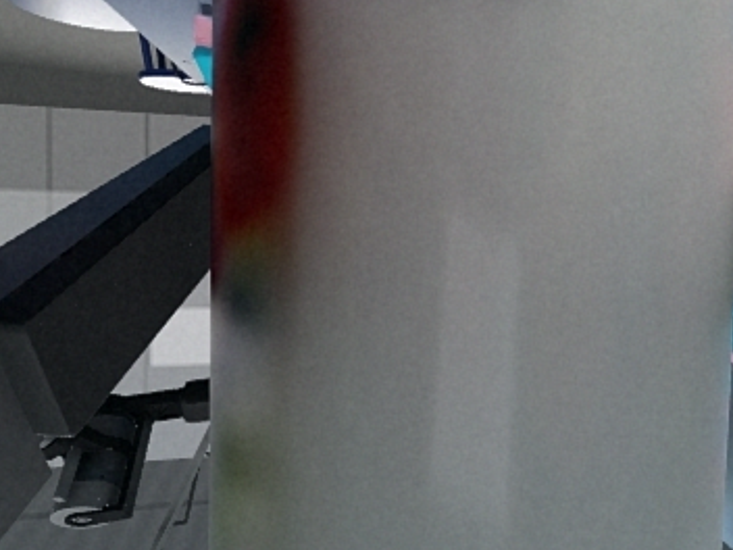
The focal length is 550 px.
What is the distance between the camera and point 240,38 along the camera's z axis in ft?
0.17

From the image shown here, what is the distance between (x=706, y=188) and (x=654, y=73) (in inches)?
0.49

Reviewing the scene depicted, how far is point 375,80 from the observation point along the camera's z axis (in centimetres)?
4.4

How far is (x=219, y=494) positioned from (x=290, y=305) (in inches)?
1.03

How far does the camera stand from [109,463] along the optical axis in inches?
27.00

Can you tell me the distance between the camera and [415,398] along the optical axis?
4.6cm

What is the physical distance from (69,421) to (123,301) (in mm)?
11

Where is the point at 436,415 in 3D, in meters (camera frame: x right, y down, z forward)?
(0.006, 0.011, 0.046)

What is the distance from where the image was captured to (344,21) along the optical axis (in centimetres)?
4.4

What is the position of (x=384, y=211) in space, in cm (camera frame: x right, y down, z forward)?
(0.2, -0.5, 4.5)

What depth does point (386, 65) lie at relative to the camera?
0.04m

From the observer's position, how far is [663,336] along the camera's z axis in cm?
4.6

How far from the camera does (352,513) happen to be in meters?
0.05

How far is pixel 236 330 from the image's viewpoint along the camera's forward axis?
58mm

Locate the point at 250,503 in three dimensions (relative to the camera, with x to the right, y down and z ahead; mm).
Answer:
(-10, 21, 58)

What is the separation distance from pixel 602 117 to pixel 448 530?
36 mm
